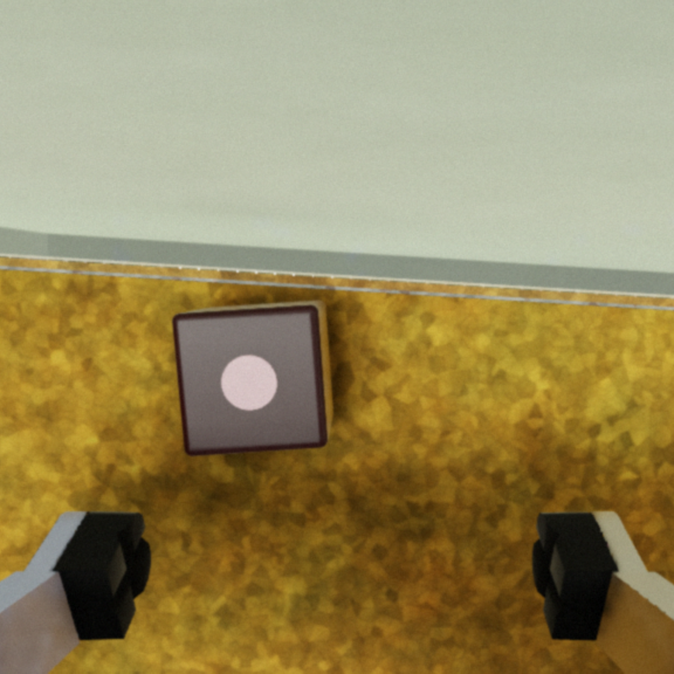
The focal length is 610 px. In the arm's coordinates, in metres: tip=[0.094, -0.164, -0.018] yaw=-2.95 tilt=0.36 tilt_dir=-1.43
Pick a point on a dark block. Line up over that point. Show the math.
Dark block: pixel (245, 384)
Spot straight below the gripper: (347, 450)
Gap right in the picture ≈ -0.024 m
Gap up in the picture ≈ 0.027 m
Picture right, in the arm's axes = (cos(yaw), sin(yaw)) = (cos(-2.95), sin(-2.95)) = (-0.982, -0.190)
Picture up, in the arm's axes = (-sin(yaw), cos(yaw)) = (0.190, -0.982)
Move = gap right × picture right + gap up × picture up = -0.024 × (-0.982, -0.190) + 0.027 × (0.190, -0.982) = (0.029, -0.022) m
New position = tip + move = (0.094, -0.164) + (0.029, -0.022) = (0.123, -0.186) m
Length of the move = √(0.029² + (-0.022)²) = 0.036 m
Lined up to begin with (within 0.02 m)? 0.036 ≥ 0.02, so no
